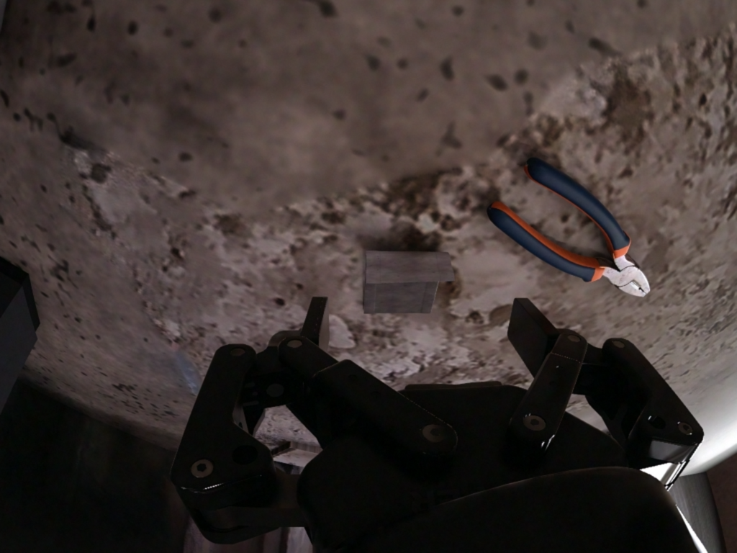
(1) Compare the point at 179,350 with the point at 648,259: which one is closer to the camera?
Solution: point at 648,259
(2) Estimate how far from the lens the point at 39,361 is. Measure in mm. Number only.
Solution: 389
(3) Estimate the camera's range to the point at 501,191. Measure in mm. Number only.
Solution: 211
(4) Range to the point at 650,72, in mm? Number only.
Solution: 145
(5) Give the depth of the point at 39,296 relative to the camera. Measure in mm. Number only.
Solution: 282
